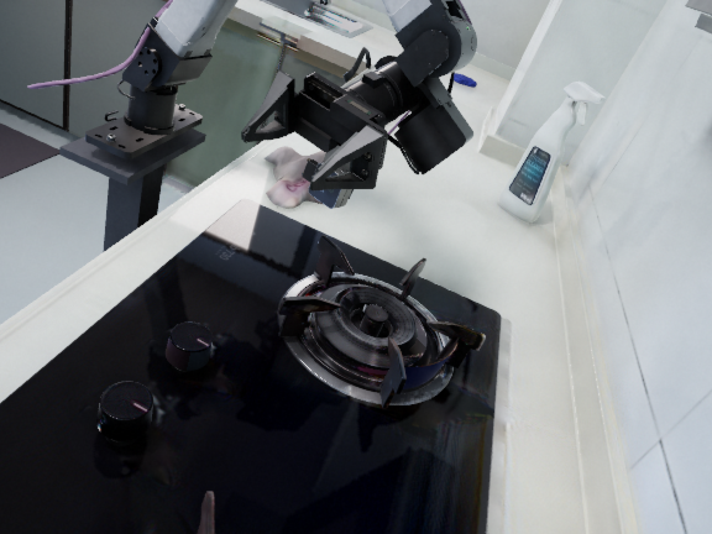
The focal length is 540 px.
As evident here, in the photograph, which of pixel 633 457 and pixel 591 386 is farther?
pixel 591 386

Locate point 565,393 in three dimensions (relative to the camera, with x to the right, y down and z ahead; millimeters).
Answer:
(264, 160, 681)

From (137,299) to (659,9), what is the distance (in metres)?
1.169

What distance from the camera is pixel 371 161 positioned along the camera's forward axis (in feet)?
1.726

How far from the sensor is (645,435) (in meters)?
0.531

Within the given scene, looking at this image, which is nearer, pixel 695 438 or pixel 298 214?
pixel 695 438

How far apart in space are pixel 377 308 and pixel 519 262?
1.312ft

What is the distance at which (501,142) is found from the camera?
1.306m

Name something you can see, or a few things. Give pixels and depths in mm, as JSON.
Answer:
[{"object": "black knob", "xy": [135, 407], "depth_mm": 412}, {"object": "gas hob", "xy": [413, 378], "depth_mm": 558}, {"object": "white spray bottle", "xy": [530, 168], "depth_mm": 1040}]

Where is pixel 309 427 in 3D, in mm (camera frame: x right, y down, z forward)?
(-43, 149, 500)

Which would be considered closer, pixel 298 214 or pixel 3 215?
pixel 298 214

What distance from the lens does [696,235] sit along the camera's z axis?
0.602m

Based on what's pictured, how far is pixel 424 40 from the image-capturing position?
0.541 m

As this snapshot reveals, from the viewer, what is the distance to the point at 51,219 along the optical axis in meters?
1.823

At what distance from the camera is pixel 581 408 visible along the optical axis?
0.649 metres

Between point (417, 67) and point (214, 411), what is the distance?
0.391 meters

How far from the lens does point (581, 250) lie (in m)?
0.940

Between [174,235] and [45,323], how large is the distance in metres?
0.204
